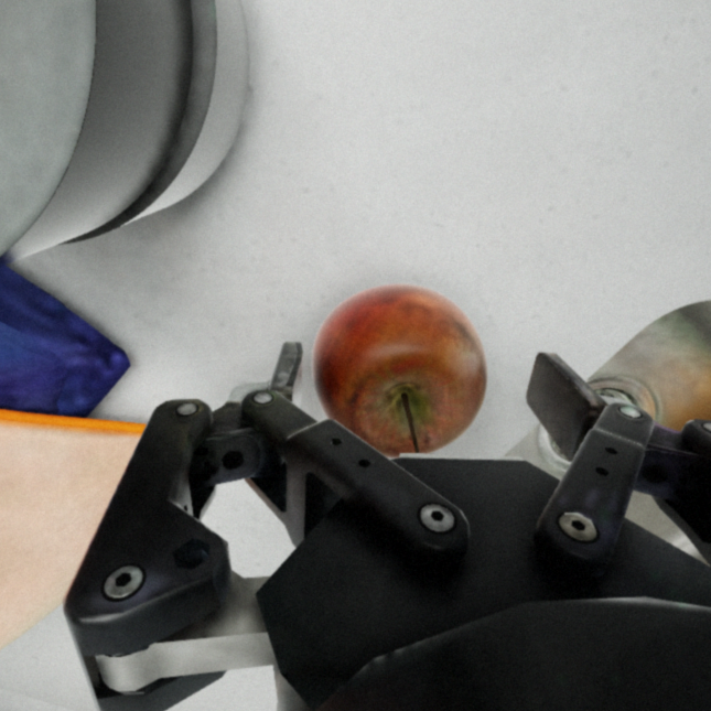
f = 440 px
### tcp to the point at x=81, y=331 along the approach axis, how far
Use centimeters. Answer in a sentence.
The approach-axis offset between the TCP and the point at x=81, y=331 is 1.0 centimeters.

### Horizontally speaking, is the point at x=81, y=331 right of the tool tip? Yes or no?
no

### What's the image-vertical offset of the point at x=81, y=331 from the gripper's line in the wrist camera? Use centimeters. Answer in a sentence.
In the tool frame, the up-or-down offset from the tool line to the point at x=81, y=331 is 0.7 centimeters up.

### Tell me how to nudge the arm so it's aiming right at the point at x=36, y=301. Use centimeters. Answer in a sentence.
Getting the TCP in line with the point at x=36, y=301 takes 14.7 centimeters to the left and 2.0 centimeters up.

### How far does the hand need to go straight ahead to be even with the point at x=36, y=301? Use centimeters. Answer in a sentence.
Looking down the gripper's axis, the fingertips are behind the point at x=36, y=301 by 0.8 centimeters.

